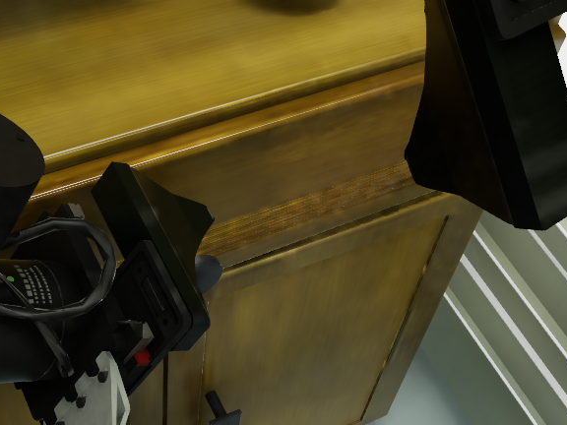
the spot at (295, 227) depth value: 64.6 centimetres
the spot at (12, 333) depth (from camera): 40.5 centimetres
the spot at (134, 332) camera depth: 41.6 centimetres
